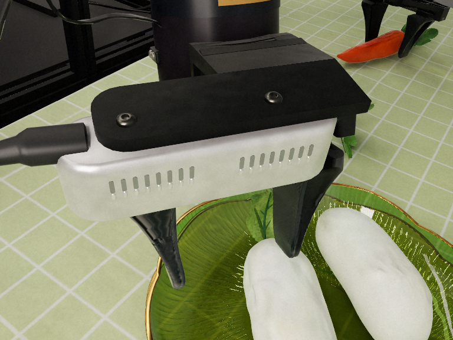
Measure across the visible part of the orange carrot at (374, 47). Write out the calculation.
Physical span ≈ 3.3 cm
Opposite edges: (371, 40), (379, 58)
Apparent span = sqrt((379 - 371)^2 + (58 - 40)^2) = 20 px
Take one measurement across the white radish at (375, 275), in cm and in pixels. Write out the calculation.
Physical span ≈ 5.1 cm
Opposite edges: (346, 293), (406, 257)
Apparent span = sqrt((406 - 346)^2 + (293 - 257)^2) = 70 px
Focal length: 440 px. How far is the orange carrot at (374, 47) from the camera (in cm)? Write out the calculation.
Depth = focal length * physical span / apparent span = 440 * 3.3 / 20 = 72.6 cm
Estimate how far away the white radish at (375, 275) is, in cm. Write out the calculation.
Depth = focal length * physical span / apparent span = 440 * 5.1 / 70 = 32.1 cm
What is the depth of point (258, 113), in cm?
13.1
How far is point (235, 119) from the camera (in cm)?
12.8
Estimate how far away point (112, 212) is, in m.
0.131
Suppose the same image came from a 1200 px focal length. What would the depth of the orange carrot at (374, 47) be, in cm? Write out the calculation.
Depth = focal length * physical span / apparent span = 1200 * 3.3 / 20 = 198.0 cm
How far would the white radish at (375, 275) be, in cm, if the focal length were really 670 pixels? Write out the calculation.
Depth = focal length * physical span / apparent span = 670 * 5.1 / 70 = 48.8 cm
